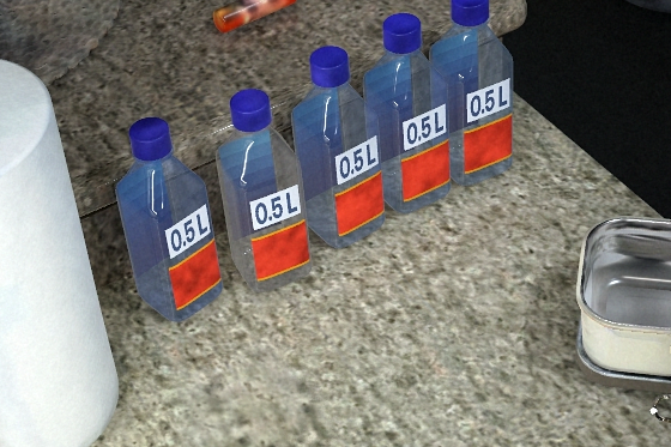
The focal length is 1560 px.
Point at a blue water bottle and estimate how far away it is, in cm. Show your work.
Position in the image: (180, 253)
Opposite edges: (127, 244), (211, 225)
Apparent size = √((211 − 127)² + (244 − 225)²) = 86 px
Physical size ≈ 7.1 cm
Distance from the camera = focal length × physical size ÷ apparent size = 1560 × 7.1 ÷ 86 = 128.8 cm
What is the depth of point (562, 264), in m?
1.275
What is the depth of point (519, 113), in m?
1.422
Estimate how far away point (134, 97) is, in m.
1.300
